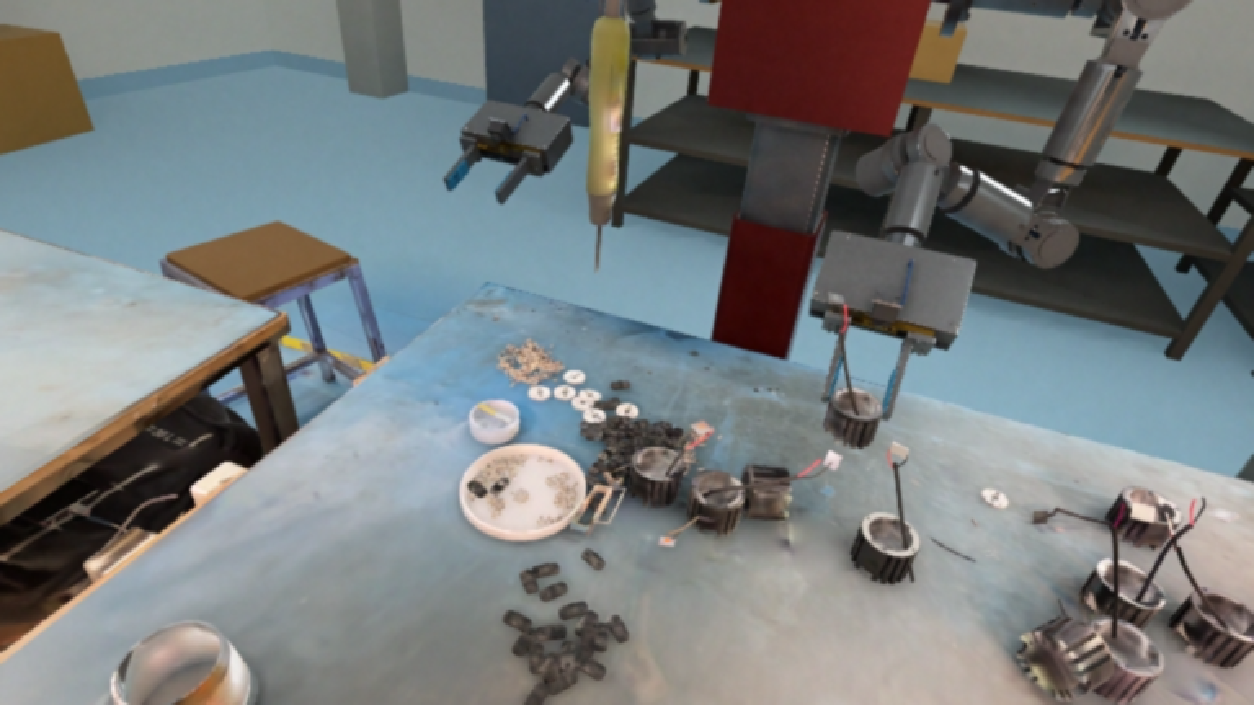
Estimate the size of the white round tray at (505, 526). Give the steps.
Physical span ≈ 11.8 cm
Opposite edges: (460, 492), (586, 492)
Apparent span = 586 - 460 = 126 px
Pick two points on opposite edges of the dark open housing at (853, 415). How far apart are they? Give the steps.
Physical span ≈ 6.1 cm
Opposite edges: (843, 447), (862, 390)
Apparent span = √((862 - 843)² + (447 - 390)²) = 60 px
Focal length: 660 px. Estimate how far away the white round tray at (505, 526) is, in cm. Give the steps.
Depth = focal length × physical span / apparent span = 660 × 11.8 / 126 = 61.8 cm
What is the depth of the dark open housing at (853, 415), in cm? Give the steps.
Depth = focal length × physical span / apparent span = 660 × 6.1 / 60 = 67.1 cm
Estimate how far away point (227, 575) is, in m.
0.535
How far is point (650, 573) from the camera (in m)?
0.569
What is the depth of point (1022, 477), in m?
0.713
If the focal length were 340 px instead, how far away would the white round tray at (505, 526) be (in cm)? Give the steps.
Depth = focal length × physical span / apparent span = 340 × 11.8 / 126 = 31.8 cm
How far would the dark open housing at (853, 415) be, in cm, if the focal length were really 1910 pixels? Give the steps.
Depth = focal length × physical span / apparent span = 1910 × 6.1 / 60 = 194.2 cm
